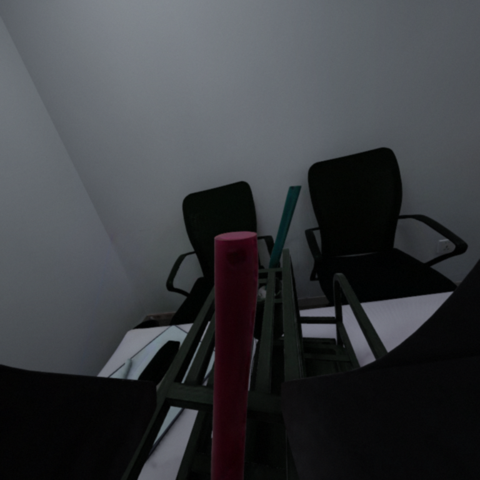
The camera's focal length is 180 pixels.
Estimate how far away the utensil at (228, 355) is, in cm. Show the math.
Physical size ~ 2.0 cm
Edge pixels: (215, 355), (251, 355)
Size in the image = 251 - 215 = 36 px
Depth = focal length * physical size / size in the image = 180 * 2.0 / 36 = 10.0 cm
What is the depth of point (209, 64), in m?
0.984
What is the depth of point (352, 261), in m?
1.112
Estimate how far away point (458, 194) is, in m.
1.075
